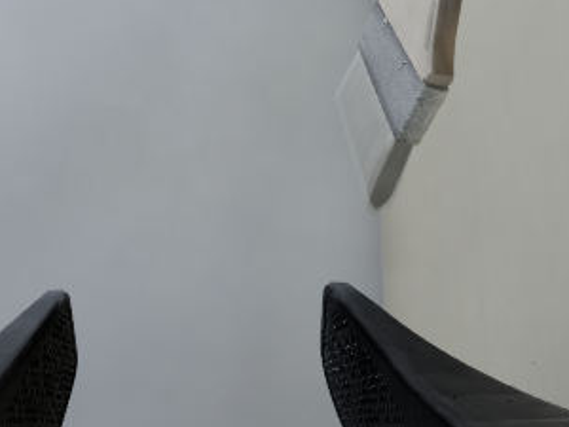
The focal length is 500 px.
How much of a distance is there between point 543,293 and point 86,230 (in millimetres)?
399

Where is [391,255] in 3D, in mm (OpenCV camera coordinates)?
(108, 43, 574)

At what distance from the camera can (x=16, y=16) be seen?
1.823ft

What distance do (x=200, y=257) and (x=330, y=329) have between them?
42.1 centimetres

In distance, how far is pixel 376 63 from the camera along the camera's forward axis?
10.46 inches

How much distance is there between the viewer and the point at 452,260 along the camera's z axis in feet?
1.536

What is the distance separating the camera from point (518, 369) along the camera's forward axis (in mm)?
379

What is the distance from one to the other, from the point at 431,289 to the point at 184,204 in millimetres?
259

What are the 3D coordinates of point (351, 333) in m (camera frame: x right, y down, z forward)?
(0.012, 0.024, 0.108)

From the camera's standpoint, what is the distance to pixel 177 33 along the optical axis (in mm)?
615

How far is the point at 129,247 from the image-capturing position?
0.508 meters

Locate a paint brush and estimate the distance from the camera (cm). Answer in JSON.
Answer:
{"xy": [418, 29], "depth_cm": 22.7}

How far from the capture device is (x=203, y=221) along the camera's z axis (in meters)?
0.542

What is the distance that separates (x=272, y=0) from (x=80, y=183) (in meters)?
0.366

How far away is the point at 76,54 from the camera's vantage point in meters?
0.563
